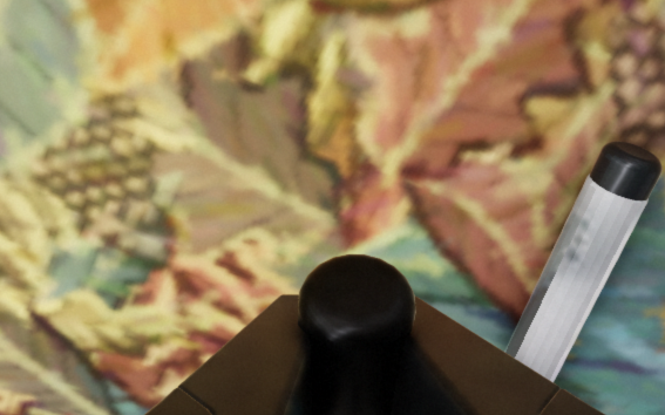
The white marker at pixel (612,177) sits 180 mm from the camera.
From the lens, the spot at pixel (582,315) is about 195 mm away.
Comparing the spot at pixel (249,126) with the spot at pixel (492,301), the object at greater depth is the spot at pixel (492,301).
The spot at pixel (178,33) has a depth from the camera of 168 mm.
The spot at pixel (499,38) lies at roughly 173 mm from the camera.
